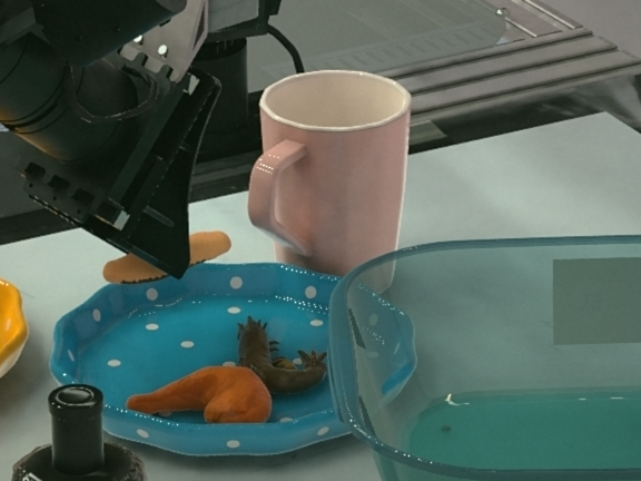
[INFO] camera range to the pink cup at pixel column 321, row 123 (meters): 1.95
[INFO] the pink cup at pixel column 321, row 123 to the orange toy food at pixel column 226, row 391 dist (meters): 0.23
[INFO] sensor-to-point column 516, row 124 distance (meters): 2.17
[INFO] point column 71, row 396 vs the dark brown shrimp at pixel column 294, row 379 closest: point column 71, row 396
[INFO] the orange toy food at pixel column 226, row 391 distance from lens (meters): 1.78
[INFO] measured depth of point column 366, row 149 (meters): 1.88
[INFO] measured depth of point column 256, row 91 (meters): 2.18
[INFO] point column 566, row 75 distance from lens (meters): 2.22
